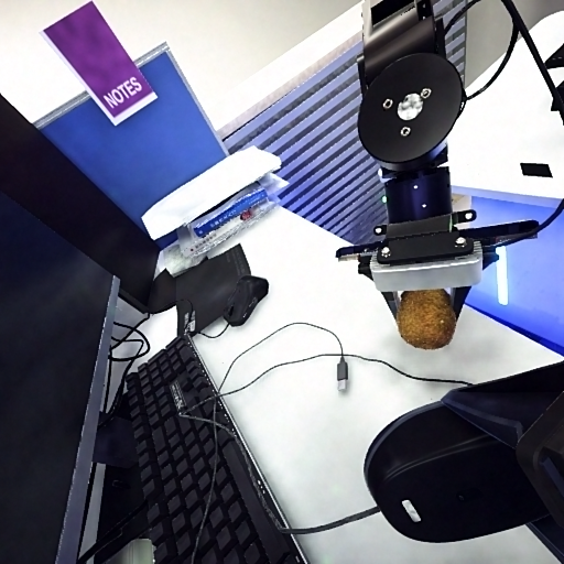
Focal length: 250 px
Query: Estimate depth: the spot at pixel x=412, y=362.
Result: About 306 mm
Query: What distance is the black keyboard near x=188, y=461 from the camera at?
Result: About 308 mm
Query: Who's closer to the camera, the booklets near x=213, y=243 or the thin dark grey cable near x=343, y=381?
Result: The thin dark grey cable
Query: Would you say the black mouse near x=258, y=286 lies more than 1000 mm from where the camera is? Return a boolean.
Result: False
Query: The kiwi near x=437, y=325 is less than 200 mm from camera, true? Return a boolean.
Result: False
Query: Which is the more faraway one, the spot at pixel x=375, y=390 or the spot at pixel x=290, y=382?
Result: The spot at pixel x=290, y=382
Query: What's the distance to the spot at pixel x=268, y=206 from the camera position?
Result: About 723 mm
